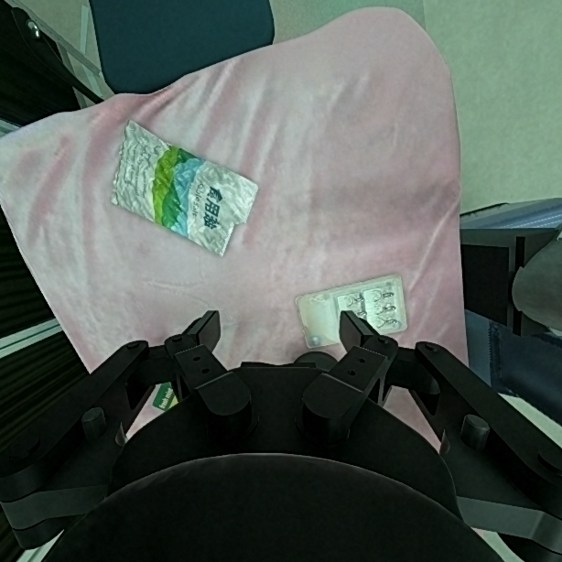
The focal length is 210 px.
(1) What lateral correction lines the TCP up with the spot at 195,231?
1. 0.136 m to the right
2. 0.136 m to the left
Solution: 2.
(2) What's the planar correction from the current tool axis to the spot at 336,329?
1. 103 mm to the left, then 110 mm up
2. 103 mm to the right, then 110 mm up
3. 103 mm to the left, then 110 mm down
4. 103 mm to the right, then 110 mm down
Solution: 4.
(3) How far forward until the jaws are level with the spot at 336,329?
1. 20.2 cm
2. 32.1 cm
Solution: 1.
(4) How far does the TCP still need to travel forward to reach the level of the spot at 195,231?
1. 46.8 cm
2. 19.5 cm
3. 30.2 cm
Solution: 2.
